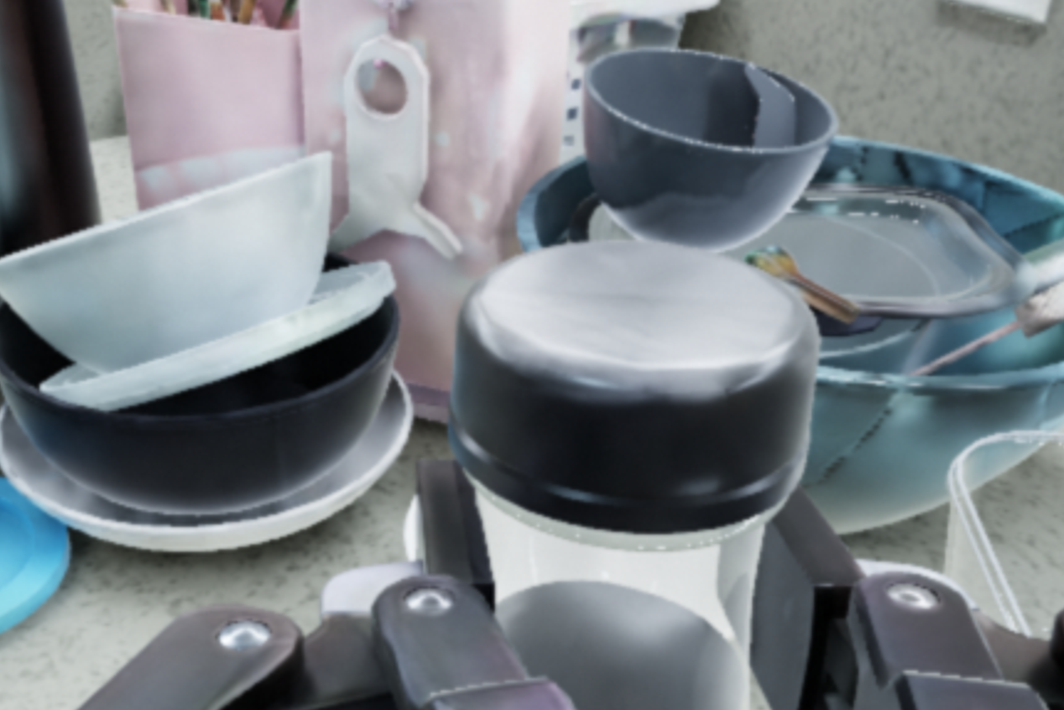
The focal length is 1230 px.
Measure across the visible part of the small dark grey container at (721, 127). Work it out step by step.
Real size ~ 9.6 cm
Edge pixels: (584, 131), (816, 168)
Size in the image = sqrt((816 - 584)**2 + (168 - 131)**2) = 235 px
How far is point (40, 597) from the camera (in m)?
0.48
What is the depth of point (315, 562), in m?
0.51
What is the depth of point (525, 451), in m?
0.13
